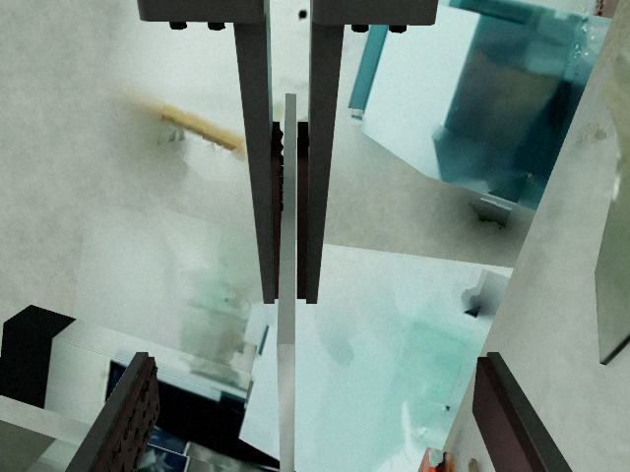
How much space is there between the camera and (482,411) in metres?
0.171

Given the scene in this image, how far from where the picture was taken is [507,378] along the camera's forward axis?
165 mm

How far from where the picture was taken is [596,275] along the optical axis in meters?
0.496

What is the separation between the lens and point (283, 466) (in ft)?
0.567

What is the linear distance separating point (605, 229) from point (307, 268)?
402mm

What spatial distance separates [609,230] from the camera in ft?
1.625

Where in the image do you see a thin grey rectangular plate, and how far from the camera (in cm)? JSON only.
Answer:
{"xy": [288, 343], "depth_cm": 13.8}

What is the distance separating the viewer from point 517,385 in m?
0.161

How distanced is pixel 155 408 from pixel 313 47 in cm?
11.1

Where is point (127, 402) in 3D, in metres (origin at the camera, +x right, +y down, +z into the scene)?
(-0.048, 0.043, 0.156)

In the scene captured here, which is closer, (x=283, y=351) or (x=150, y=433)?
(x=283, y=351)

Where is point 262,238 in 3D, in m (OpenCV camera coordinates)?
(-0.015, 0.001, 0.176)

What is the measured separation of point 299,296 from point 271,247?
0.075 feet

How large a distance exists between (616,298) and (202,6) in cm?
41.5

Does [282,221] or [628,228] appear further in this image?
[628,228]

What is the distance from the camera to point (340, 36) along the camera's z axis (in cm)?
13.7

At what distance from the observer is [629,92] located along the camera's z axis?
541 millimetres

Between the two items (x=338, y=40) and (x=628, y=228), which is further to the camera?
(x=628, y=228)
